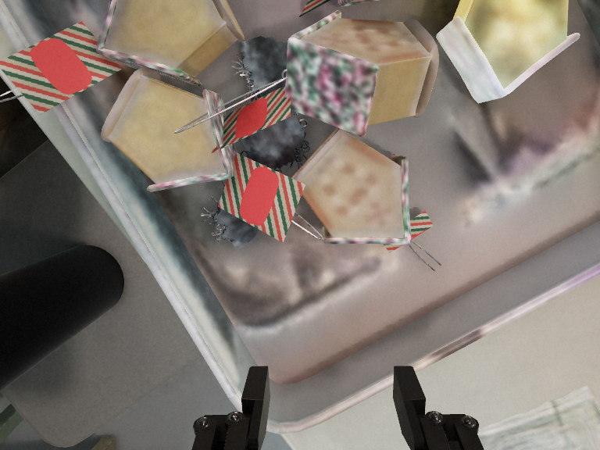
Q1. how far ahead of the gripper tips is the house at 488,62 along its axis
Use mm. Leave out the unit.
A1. 130

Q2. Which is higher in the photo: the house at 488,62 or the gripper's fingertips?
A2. the house at 488,62

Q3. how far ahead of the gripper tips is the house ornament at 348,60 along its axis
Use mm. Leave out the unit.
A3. 100

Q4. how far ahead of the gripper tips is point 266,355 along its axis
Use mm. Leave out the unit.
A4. 138

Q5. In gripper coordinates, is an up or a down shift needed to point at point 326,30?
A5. up

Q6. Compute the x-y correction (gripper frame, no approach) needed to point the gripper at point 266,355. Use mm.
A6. 40 to the left, then 82 down

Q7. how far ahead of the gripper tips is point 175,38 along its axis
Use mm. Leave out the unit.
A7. 134

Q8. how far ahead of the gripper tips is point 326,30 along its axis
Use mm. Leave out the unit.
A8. 131

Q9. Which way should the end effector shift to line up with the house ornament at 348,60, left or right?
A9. right

